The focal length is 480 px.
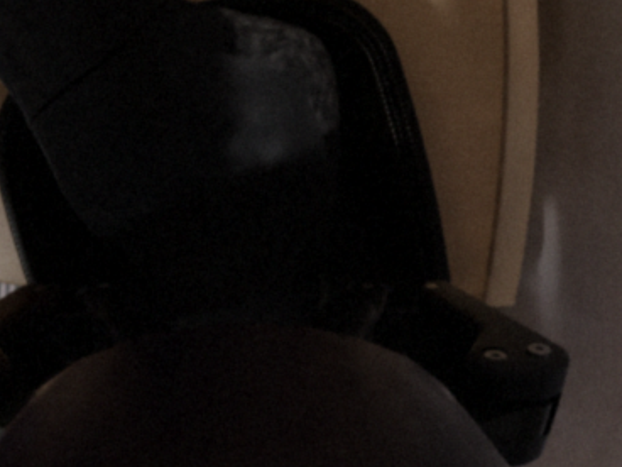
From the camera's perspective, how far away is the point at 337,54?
0.564 ft

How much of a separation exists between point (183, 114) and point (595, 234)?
271 mm

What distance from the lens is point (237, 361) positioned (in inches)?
1.78

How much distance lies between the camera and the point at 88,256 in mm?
185

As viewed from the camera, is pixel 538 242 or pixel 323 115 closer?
pixel 323 115

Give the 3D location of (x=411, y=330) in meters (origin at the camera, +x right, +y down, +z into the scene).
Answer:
(0.029, 0.028, 0.137)

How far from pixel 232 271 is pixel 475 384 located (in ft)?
0.299

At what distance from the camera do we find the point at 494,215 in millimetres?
221

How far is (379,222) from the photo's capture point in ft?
0.651

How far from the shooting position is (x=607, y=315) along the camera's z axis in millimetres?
261

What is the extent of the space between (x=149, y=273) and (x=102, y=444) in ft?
0.419

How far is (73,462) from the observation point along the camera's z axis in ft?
0.102

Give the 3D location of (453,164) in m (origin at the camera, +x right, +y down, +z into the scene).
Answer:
(0.066, -0.030, 0.213)

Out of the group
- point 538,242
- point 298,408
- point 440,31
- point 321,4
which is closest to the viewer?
point 298,408

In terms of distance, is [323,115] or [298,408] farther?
[323,115]

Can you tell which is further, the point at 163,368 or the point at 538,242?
the point at 538,242

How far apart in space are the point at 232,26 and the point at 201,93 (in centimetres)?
2.3

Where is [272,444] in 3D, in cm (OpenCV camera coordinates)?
(-0.2, 1.5, 3.3)

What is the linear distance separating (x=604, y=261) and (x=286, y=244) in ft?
0.726

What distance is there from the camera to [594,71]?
27.6 centimetres

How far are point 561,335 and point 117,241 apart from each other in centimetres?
29.4

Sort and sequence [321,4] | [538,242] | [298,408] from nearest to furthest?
[298,408]
[321,4]
[538,242]

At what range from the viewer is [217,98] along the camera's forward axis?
13.0 cm
